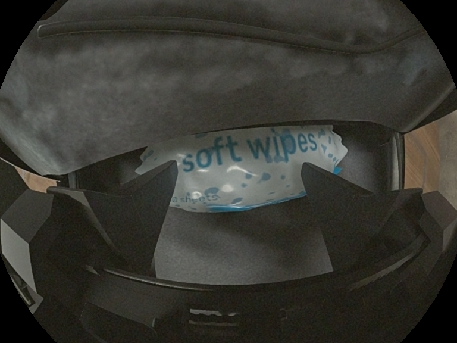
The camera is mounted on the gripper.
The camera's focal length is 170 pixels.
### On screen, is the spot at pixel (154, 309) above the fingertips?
no

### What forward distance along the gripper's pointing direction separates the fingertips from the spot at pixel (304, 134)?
4.3 cm

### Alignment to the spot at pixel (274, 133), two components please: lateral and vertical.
right: 3.2 cm; up: 1.2 cm

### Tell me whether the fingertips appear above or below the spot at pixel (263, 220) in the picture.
above

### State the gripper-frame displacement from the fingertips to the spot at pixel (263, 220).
right: 2.5 cm; down: 6.6 cm; forward: 1.3 cm

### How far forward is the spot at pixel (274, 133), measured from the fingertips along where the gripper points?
4.0 cm

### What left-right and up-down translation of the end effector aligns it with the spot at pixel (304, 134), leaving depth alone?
right: 6.3 cm; up: 1.2 cm

